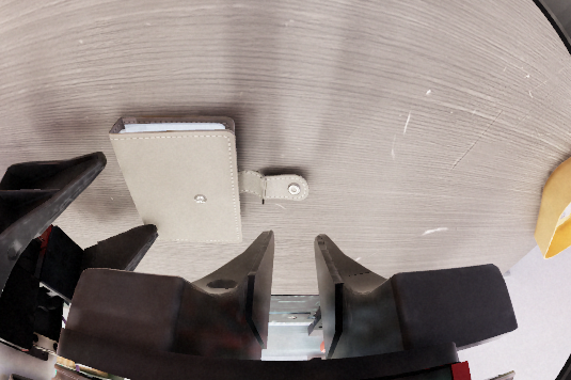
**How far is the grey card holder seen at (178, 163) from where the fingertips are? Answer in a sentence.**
The gap between the jaw tips and the grey card holder is about 7.8 cm.

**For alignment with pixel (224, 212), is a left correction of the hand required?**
yes

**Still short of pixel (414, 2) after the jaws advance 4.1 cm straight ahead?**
yes

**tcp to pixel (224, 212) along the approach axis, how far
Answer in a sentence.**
Along the tool axis, pixel (224, 212) sits beyond the tool tip by 3.2 cm.

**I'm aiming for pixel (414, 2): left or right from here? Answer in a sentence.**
Compared with the jaws, pixel (414, 2) is off to the right.

